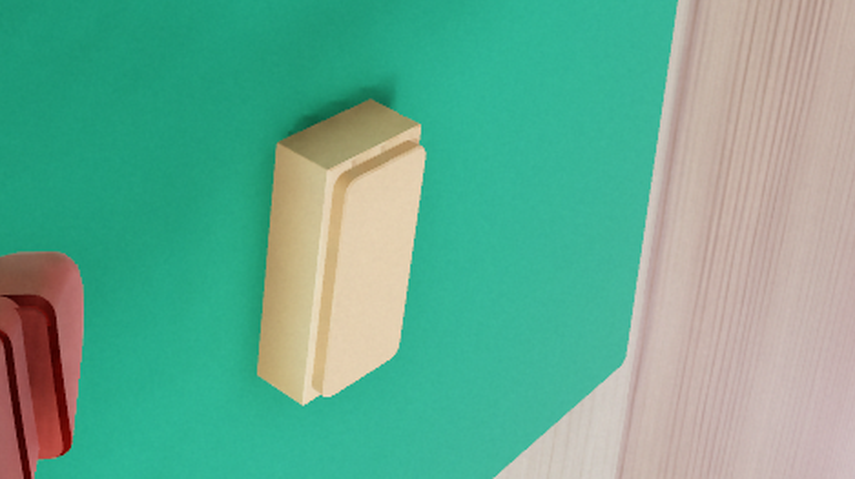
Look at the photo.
**Question:** Tell me whether the jaws would still fall short of the beige toy brick at column 330, row 230 once pushed 13 cm along their axis. Yes or no?
**Answer:** no

